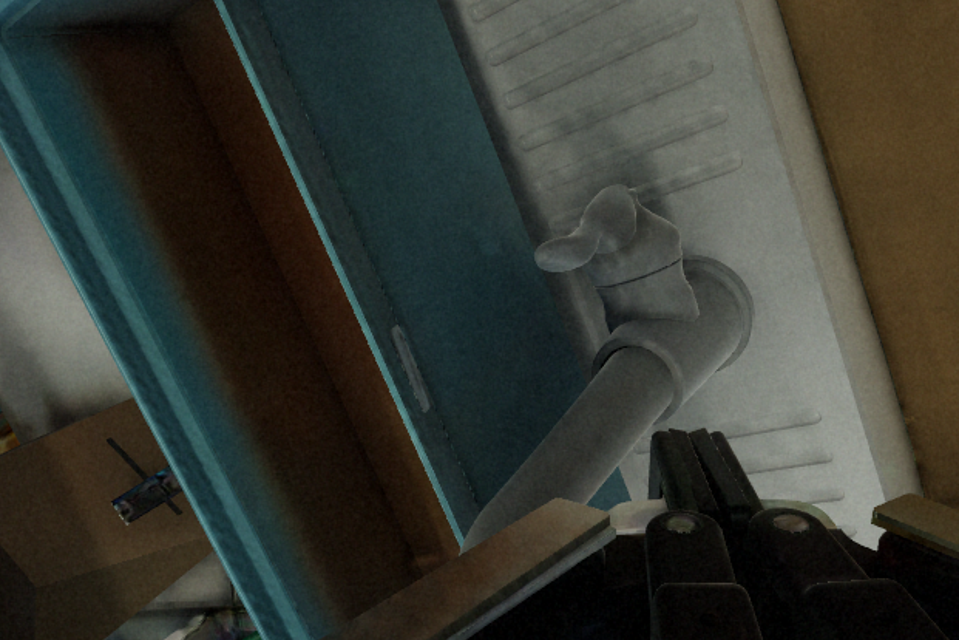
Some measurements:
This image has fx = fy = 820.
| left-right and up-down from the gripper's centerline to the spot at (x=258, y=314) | Left: 127 millimetres / up: 0 millimetres. |
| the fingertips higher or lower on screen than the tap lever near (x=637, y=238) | Lower. |
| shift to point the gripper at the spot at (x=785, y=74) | Right: 80 millimetres / up: 80 millimetres. |
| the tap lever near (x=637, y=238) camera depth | 283 millimetres. |
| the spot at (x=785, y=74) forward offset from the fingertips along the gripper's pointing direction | 227 millimetres. |
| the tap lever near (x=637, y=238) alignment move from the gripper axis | Right: 5 millimetres / up: 26 millimetres. |
